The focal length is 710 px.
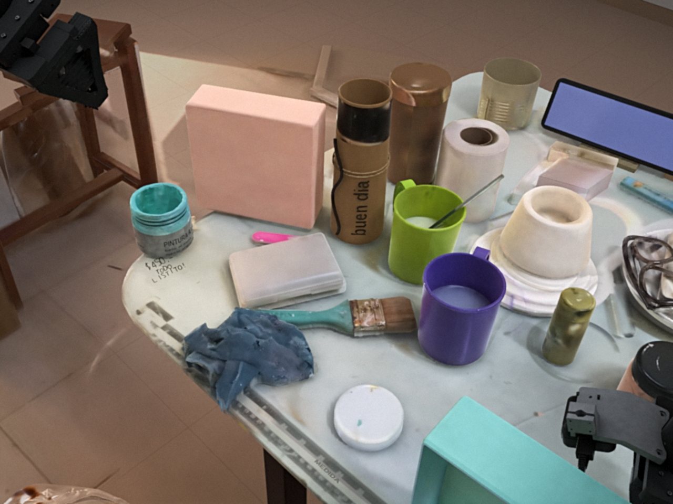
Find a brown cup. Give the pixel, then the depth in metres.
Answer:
(360, 175), 0.834 metres

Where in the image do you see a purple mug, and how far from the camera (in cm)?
[475, 290], 78.4 cm

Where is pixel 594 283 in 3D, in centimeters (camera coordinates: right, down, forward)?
(31.1, 3.8, 85.2)

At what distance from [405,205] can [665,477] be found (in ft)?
1.425

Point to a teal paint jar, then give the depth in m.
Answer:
[164,232], 0.849 m

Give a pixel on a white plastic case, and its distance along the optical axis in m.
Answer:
[256,289], 0.812 m

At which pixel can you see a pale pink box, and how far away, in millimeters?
(283, 160), 856 millimeters

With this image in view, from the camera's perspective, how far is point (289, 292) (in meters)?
0.812

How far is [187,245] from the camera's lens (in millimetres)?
885

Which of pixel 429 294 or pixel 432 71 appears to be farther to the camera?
pixel 432 71

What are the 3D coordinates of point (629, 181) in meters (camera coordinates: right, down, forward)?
(0.416, -0.100, 1.006)

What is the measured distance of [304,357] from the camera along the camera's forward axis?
2.449ft

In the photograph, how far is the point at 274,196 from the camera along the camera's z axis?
0.900 m

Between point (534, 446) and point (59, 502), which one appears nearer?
point (534, 446)

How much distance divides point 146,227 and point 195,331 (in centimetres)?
17.6

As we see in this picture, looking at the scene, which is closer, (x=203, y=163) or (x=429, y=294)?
(x=429, y=294)

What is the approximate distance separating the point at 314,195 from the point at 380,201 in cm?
8.5

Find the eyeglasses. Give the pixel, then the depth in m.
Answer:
(635, 254), 0.859 m

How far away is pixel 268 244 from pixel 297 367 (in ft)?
0.613

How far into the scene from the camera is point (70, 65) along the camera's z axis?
53.8 cm

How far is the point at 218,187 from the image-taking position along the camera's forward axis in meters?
0.915

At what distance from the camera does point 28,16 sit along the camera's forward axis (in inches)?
19.50

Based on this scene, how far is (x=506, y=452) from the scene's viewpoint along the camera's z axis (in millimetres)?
500
